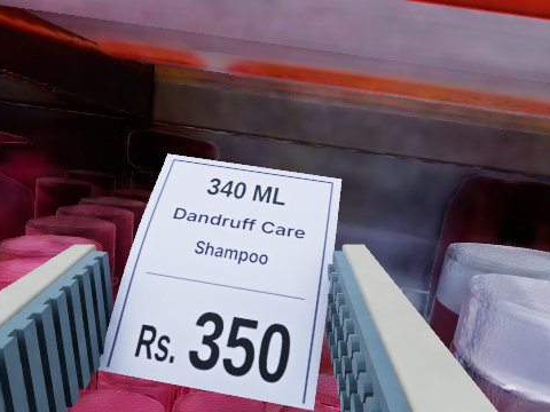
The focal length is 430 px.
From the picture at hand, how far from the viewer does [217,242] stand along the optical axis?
8.6 centimetres

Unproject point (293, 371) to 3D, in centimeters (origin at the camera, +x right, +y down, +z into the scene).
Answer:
(0.3, 3.0, 7.7)

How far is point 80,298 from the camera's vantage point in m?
0.071

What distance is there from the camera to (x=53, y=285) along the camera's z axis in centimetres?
6.6

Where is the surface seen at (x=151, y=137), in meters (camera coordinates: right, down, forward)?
(-0.147, -0.082, 0.511)

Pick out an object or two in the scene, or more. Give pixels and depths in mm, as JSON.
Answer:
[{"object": "white price label", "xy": [224, 304], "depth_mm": 81}]

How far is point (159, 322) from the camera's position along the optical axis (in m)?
0.080

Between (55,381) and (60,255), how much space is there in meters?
0.023

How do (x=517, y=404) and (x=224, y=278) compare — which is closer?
(x=224, y=278)

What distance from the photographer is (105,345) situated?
0.079 meters

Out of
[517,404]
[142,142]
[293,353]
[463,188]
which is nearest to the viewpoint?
[293,353]

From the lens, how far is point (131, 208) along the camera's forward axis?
1.101 ft

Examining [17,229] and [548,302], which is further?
[17,229]

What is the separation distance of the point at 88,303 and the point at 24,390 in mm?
20

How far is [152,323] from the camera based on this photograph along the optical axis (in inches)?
3.16

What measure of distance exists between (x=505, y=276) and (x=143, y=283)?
0.436 ft

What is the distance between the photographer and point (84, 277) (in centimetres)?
7.1

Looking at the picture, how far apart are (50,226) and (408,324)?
0.255 metres
